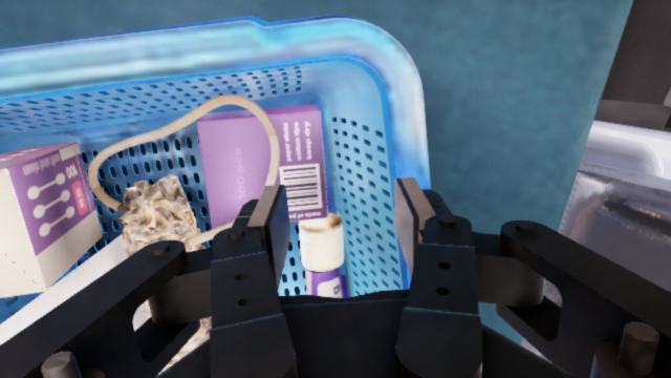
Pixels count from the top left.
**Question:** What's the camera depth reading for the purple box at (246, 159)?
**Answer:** about 248 millimeters

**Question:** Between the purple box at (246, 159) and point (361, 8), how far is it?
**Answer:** about 124 millimeters

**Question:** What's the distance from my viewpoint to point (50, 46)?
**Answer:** about 173 millimeters

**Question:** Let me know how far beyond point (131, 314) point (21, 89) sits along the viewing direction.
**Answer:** about 82 millimeters

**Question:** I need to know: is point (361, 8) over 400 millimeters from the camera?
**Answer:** nope

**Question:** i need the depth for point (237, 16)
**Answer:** about 273 millimeters

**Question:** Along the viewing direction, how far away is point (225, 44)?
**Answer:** about 181 millimeters

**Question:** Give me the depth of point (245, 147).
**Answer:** about 246 millimeters

